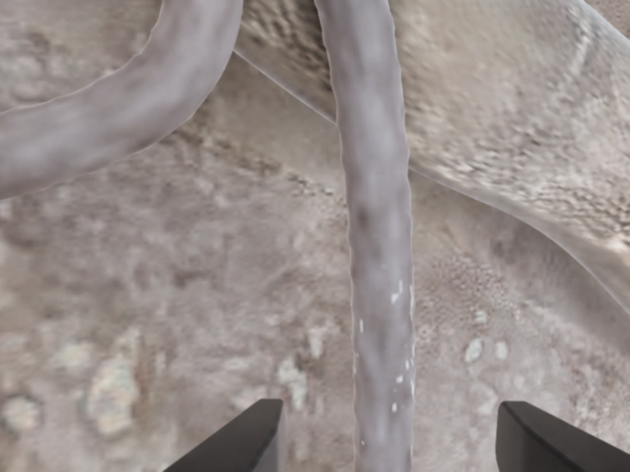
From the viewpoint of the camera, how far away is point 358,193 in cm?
9.9

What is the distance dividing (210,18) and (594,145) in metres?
0.080

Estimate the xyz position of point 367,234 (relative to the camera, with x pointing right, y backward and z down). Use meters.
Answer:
(0.008, -0.100, 0.000)

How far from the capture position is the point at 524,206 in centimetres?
13.8

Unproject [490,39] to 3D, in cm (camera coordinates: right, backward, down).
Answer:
(2.9, -10.8, -3.3)

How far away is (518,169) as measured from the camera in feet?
0.411

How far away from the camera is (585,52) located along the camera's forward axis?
118mm

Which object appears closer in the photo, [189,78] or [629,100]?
[189,78]

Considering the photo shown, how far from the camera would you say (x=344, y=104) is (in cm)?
9.5

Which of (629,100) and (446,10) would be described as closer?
(446,10)

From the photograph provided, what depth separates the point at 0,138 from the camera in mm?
77

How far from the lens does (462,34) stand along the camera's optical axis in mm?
106

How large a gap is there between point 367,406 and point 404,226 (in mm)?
31

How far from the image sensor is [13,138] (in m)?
0.077

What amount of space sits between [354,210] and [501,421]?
0.041 meters

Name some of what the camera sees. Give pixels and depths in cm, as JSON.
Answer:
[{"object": "looped grey rod", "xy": [371, 192], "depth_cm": 9.8}]

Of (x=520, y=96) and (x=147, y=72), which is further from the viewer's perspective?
(x=520, y=96)

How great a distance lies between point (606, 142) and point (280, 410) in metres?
0.080
